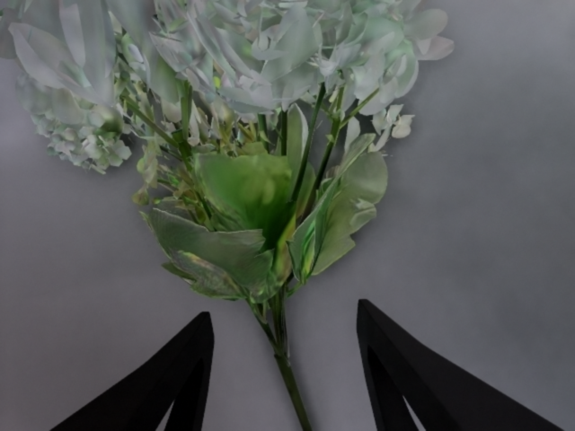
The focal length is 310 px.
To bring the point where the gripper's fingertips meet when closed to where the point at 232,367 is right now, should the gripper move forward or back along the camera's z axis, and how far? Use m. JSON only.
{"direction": "forward", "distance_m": 0.075}

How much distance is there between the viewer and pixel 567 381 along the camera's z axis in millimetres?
189

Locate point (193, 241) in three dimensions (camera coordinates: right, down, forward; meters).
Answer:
(-0.033, 0.009, 0.109)

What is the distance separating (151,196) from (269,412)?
14.7cm

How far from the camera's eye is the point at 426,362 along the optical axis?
2.64 inches

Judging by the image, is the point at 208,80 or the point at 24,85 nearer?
the point at 208,80

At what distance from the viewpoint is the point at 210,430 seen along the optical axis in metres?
0.19

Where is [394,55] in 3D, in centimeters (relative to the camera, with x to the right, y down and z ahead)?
(3.1, -4.6, 9.1)

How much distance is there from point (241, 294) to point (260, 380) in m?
0.07

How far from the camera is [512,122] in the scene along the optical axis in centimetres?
17.3

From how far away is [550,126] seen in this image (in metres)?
0.17

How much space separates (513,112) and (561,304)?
116 millimetres

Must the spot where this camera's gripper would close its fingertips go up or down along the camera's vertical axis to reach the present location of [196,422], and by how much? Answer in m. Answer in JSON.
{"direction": "down", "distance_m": 0.024}

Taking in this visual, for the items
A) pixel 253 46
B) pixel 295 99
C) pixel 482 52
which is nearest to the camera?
pixel 253 46

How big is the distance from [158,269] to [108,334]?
50 mm

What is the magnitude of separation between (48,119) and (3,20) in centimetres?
6.7

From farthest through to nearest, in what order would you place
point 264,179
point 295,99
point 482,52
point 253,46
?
point 482,52 > point 264,179 > point 295,99 > point 253,46

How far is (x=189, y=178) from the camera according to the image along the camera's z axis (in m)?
0.13

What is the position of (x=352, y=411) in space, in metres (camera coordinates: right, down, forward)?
(0.040, 0.119, 0.190)

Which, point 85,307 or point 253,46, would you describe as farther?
point 85,307

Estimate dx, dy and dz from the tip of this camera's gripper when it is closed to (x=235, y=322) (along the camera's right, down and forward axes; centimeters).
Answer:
(-2.9, 2.6, 7.2)

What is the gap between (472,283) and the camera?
182 millimetres

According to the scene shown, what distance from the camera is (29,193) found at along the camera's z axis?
0.576ft

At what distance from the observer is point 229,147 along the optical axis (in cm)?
14.3

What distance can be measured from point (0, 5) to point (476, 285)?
303 mm

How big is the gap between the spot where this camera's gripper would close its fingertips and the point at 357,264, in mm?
81
